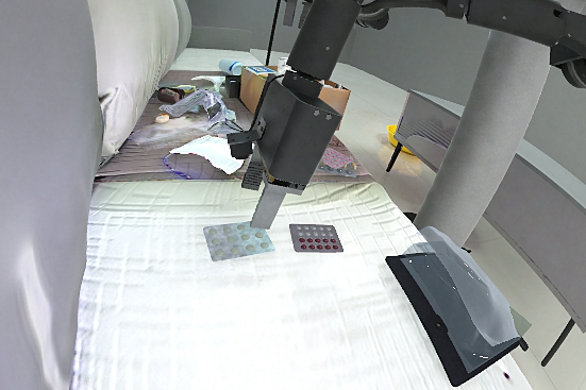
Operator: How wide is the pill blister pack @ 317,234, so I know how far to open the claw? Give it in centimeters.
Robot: Approximately 6.4 cm.
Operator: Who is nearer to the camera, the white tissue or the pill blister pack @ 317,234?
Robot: The pill blister pack.
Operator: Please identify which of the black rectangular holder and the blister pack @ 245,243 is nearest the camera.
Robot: The black rectangular holder.
